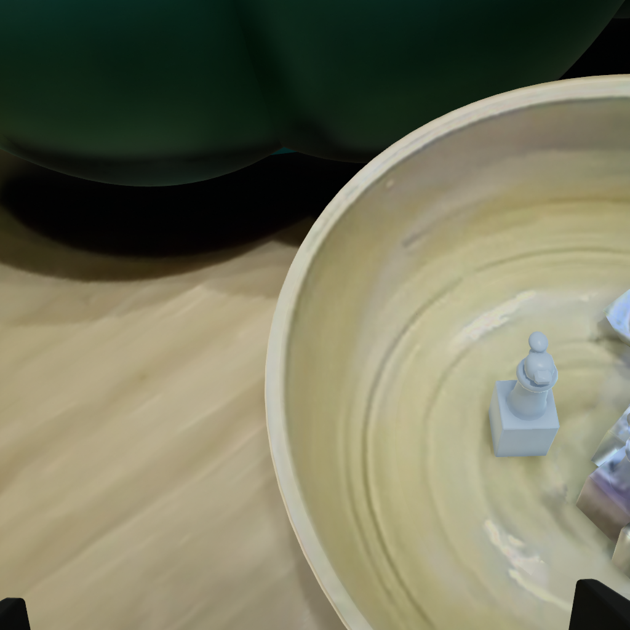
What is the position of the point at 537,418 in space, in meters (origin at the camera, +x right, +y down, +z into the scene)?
(0.096, 0.045, 0.282)

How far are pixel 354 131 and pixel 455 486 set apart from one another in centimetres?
17.3

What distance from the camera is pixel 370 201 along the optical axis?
0.932 ft

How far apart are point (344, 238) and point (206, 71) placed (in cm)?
8.9

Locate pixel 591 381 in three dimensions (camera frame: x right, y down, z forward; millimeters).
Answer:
(137, 33, 323)

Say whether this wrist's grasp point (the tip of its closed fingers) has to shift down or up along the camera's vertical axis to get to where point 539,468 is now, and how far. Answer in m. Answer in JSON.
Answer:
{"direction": "down", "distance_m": 0.021}

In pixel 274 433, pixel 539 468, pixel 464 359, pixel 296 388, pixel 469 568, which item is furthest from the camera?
pixel 464 359

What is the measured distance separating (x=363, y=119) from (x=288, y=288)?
4.08 inches

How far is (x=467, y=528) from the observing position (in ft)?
0.928

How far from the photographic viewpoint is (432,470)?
0.971 ft

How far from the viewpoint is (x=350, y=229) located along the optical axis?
0.919ft

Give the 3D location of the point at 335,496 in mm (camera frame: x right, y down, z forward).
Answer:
(8, 68, 247)

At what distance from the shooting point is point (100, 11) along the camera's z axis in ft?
0.796

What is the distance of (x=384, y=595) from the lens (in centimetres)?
22.8

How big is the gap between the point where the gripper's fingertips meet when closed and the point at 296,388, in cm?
13.6

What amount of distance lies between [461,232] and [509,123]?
0.056m

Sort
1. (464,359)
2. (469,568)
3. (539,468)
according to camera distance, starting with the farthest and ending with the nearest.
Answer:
(464,359) > (539,468) > (469,568)

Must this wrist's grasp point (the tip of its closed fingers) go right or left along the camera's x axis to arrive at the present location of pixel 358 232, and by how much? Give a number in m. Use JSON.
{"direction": "right", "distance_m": 0.022}

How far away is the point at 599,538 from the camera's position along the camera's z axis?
283 mm

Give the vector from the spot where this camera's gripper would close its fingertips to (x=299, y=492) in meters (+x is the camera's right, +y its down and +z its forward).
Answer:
(-0.003, 0.006, 0.097)

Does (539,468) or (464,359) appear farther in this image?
(464,359)

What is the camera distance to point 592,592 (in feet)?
0.325

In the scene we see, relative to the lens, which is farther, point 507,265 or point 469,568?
point 507,265

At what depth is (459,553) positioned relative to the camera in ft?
0.896

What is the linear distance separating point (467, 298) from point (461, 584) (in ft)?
0.452

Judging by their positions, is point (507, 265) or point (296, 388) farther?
point (507, 265)

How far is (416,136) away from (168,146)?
0.381 feet
